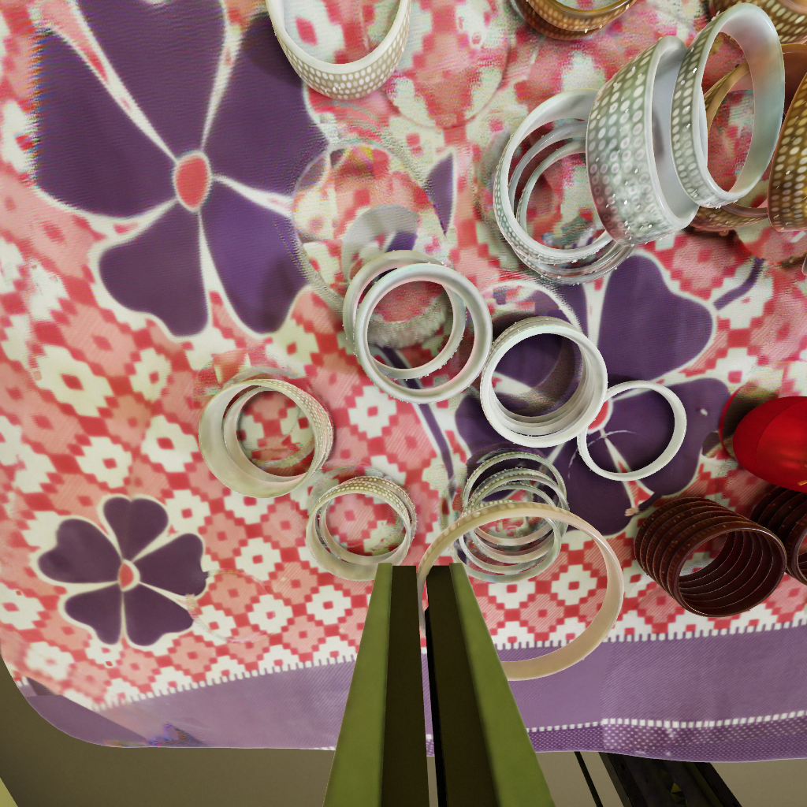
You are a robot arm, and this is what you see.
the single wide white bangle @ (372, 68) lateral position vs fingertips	2.0 centimetres to the left
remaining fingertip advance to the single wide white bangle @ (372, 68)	8.5 centimetres
